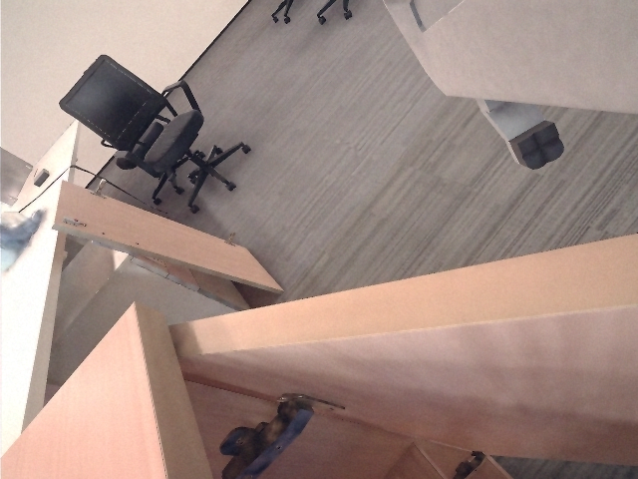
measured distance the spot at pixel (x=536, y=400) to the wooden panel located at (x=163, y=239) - 1221 millimeters
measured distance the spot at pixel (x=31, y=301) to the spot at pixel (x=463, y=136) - 1482 millimeters
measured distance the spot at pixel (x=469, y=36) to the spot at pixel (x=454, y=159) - 1238 millimeters
